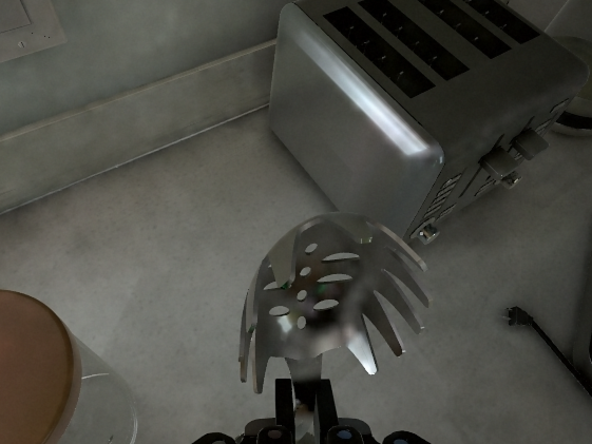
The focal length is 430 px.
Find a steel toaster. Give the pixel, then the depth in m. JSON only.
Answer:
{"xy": [441, 99], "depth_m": 0.409}

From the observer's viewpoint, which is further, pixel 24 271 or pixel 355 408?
pixel 24 271

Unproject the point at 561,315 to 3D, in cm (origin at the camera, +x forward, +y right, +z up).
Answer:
(53.3, 31.8, -11.2)

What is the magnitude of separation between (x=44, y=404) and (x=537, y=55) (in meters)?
0.525

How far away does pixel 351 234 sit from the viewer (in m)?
0.106

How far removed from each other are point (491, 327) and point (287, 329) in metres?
0.414

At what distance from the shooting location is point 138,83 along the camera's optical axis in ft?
1.631

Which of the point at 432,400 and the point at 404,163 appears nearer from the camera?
the point at 404,163

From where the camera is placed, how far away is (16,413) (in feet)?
0.760

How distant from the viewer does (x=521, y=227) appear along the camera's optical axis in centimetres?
59.1

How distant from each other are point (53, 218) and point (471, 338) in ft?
1.695

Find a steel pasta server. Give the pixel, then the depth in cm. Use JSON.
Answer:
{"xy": [338, 333], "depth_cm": 18.1}

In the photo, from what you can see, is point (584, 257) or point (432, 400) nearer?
point (432, 400)

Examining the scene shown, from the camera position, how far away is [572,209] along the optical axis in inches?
24.22

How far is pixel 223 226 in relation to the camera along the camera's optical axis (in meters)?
0.541

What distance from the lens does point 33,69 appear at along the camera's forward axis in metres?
0.411

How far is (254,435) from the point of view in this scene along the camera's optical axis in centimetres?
15.5

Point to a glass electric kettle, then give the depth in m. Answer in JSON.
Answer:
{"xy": [585, 132], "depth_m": 0.677}

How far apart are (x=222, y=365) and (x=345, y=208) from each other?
0.233 meters

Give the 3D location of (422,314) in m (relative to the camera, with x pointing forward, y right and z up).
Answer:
(0.513, 0.147, -0.108)
